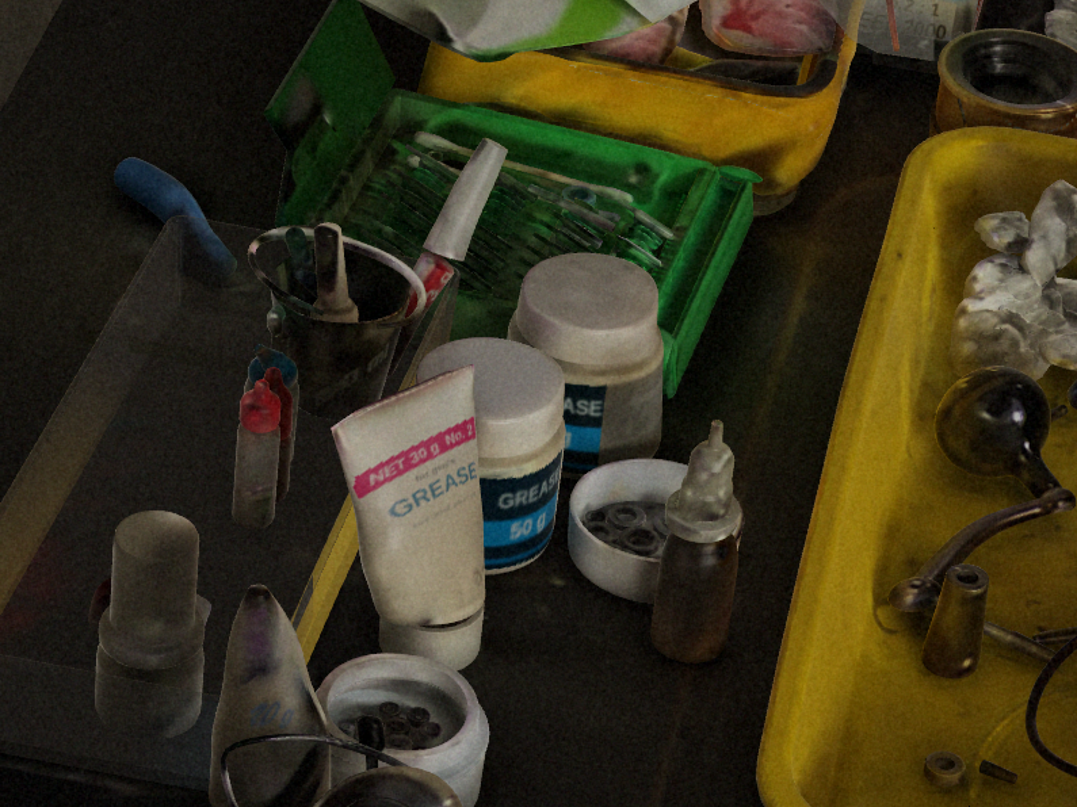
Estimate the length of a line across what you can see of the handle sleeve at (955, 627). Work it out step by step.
Physical size ≈ 3.3 cm
Edge pixels: (946, 678), (968, 564)
Size in pixels = √((968 - 946)² + (678 - 564)²) = 116 px
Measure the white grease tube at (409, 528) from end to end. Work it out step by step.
Physical size ≈ 6.6 cm
Edge pixels: (401, 389), (416, 625)
Size in pixels = √((416 - 401)² + (625 - 389)²) = 236 px
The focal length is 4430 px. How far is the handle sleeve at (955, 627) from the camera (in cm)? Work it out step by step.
Depth = focal length × physical size / size in pixels = 4430 × 3.3 / 116 = 126.0 cm
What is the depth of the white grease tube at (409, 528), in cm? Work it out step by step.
Depth = focal length × physical size / size in pixels = 4430 × 6.6 / 236 = 123.9 cm
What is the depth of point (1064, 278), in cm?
142.1
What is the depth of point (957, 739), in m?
1.225
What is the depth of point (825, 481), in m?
1.245
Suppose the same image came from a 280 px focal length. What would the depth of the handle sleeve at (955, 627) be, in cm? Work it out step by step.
Depth = focal length × physical size / size in pixels = 280 × 3.3 / 116 = 8.0 cm
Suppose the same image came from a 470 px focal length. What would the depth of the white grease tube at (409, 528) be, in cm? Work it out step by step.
Depth = focal length × physical size / size in pixels = 470 × 6.6 / 236 = 13.1 cm
